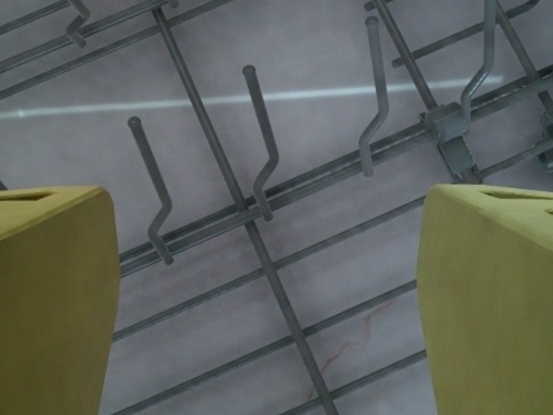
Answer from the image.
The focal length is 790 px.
the spot at pixel (140,11) observed depth - 0.34 m.
spatial distance the spot at pixel (427,166) to the spot at pixel (223,20) - 0.12 m.
farther from camera (the spot at pixel (438,110) vs the spot at pixel (34,389)) - The spot at pixel (438,110).
greater camera distance (the spot at pixel (466,214), the spot at pixel (26,168)) - The spot at pixel (26,168).
est. distance the spot at pixel (466,214) to the spot at pixel (34,389) - 0.04 m.
the spot at pixel (223,20) z-depth - 0.38 m.
range the spot at pixel (140,11) to the spot at pixel (26,168) - 0.09 m.
depth of the spot at pixel (427,166) - 0.36 m.
